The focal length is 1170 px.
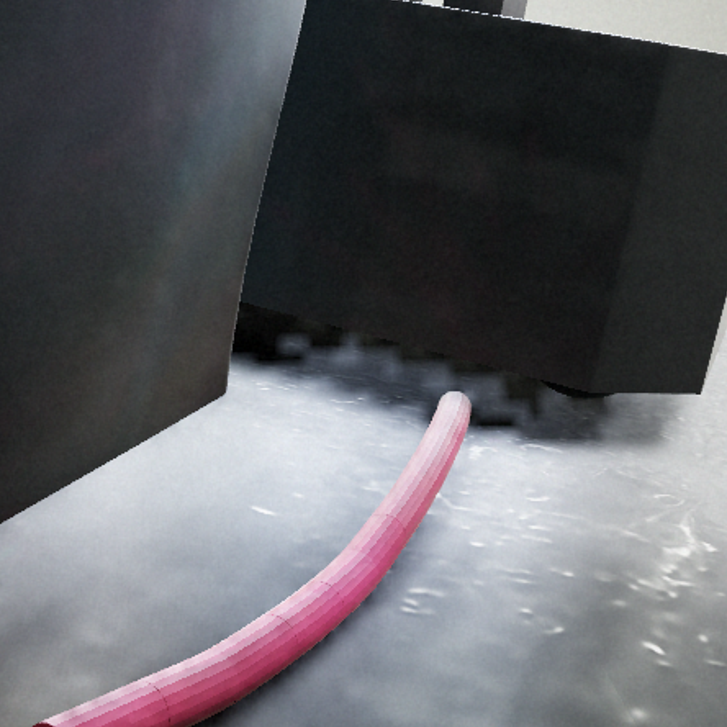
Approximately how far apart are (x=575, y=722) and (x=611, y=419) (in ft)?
1.293

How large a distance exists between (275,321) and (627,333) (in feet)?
0.993

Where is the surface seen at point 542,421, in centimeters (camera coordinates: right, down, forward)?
(12.0, 3.9, 78.1)

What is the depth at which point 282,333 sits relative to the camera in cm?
88.4

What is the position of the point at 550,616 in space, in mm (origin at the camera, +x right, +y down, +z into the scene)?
(83, 112, 517)

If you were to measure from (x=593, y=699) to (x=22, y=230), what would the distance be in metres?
0.284

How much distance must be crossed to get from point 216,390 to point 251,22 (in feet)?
0.763

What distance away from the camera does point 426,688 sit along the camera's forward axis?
44.4 centimetres

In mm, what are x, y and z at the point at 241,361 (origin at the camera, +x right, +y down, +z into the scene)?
(-84, -2, 801)

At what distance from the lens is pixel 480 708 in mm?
438

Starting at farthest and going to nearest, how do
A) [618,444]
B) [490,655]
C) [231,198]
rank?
[618,444] > [231,198] > [490,655]

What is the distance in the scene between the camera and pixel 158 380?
62.8 centimetres

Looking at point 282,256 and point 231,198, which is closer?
point 231,198

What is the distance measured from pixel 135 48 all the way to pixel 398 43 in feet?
0.927

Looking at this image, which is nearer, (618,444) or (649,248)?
(649,248)

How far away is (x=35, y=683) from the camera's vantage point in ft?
1.333

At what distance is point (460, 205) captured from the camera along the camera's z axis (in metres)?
0.722

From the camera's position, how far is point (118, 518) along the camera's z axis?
54.0 centimetres

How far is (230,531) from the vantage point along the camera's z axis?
54.6 cm

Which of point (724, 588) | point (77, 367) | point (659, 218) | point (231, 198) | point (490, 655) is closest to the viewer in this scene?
point (490, 655)

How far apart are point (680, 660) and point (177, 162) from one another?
0.316m

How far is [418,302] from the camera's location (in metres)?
0.746

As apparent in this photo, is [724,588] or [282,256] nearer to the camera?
[724,588]
